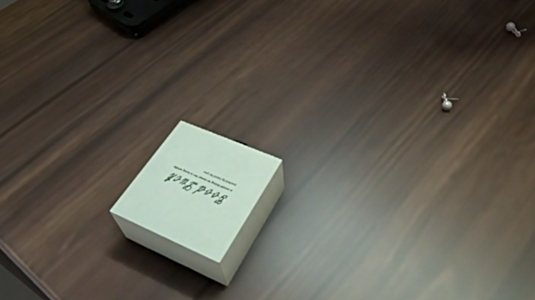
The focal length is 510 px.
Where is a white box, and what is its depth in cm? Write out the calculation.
Pixel: (180, 185)
Opposite edges: (143, 168), (261, 227)
Apparent size = sqrt((261 - 143)^2 + (227 - 168)^2) = 132 px
True size: about 8.4 cm
Distance = focal length * true size / apparent size = 510 * 8.4 / 132 = 32.5 cm
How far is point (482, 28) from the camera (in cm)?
44.2
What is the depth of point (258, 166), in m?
0.322
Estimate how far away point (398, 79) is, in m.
0.410
